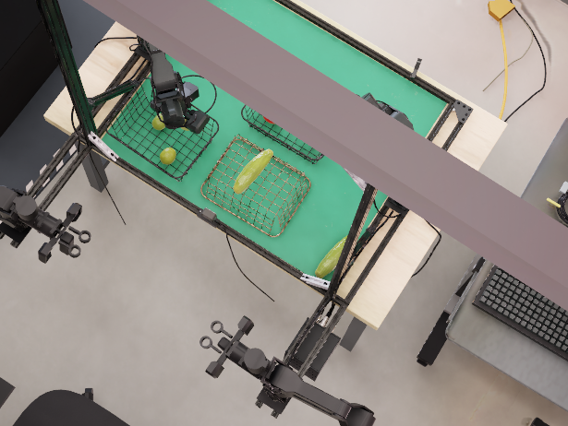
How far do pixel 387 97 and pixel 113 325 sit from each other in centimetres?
131.9

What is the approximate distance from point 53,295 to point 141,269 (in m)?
0.333

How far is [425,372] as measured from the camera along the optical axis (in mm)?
3907

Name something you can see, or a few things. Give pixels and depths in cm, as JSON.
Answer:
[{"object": "yellow-green cucumber", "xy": [259, 166], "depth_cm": 313.4}]

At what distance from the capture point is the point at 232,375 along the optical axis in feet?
12.697

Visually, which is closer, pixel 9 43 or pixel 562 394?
pixel 562 394

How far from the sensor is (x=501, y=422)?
3865 mm

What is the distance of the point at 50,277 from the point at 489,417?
5.483 ft

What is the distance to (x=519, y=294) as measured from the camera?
3131 mm

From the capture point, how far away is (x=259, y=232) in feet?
10.664

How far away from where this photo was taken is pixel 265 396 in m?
3.087

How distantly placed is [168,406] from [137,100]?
1.138 m

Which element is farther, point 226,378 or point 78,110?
point 226,378

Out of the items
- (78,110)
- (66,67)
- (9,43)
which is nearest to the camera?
(66,67)

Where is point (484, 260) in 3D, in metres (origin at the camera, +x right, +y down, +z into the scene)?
(0.596, 0.141, 3.206)

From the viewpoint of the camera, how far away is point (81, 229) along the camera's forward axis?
400.6cm

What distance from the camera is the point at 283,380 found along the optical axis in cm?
289.7

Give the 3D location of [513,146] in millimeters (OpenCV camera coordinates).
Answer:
(889, -260, 4186)
